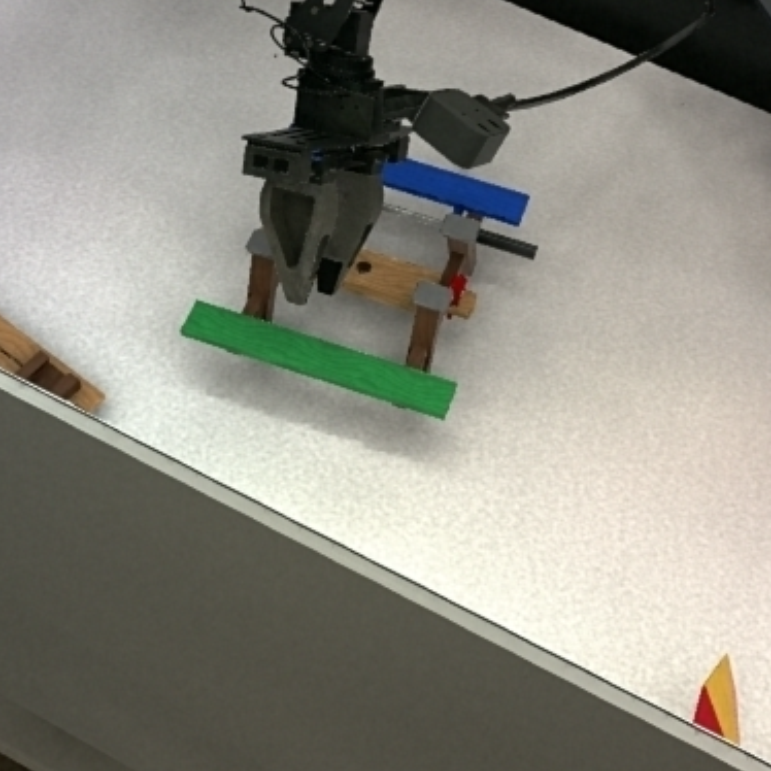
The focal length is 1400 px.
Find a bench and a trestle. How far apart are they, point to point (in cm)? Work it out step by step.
Bench: pixel (320, 355), depth ≈ 95.1 cm
Trestle: pixel (433, 297), depth ≈ 94.8 cm
Difference across the image ≈ 8.6 cm
Depth difference = 95.1 − 94.8 = 0.3 cm
Straight-line distance = √(difference across the image² + depth difference²) = √(8.6² + 0.3²) = 8.6 cm
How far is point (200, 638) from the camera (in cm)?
57.3
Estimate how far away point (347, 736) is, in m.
0.581
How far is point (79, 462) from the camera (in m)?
0.484
